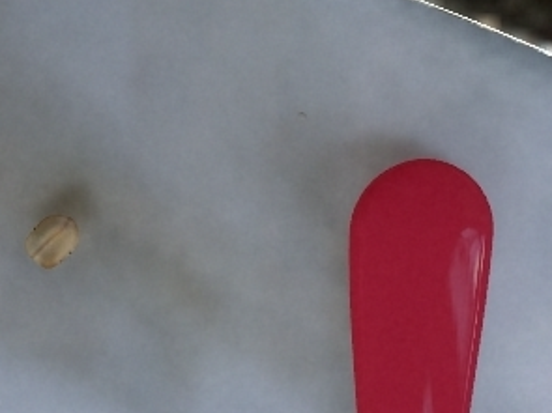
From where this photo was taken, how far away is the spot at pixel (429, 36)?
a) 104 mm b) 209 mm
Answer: a
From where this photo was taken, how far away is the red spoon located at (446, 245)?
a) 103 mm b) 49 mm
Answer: a
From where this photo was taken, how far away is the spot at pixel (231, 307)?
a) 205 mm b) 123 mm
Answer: b
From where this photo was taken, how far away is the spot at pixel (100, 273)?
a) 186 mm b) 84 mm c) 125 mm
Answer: c
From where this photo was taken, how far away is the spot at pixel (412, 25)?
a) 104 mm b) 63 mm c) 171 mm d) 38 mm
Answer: a
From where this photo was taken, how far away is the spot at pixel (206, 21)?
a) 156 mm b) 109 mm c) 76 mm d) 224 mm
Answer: b
